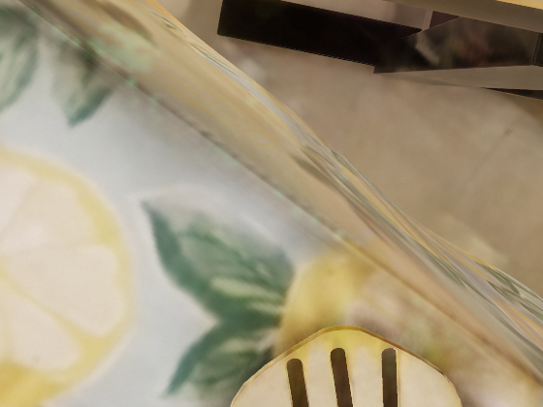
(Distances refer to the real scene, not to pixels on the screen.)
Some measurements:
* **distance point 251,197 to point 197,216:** 1.5 cm
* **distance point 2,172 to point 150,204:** 3.8 cm
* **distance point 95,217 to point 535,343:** 17.7 cm
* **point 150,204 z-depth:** 14.1 cm
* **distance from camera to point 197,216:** 14.2 cm
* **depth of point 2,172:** 14.0 cm
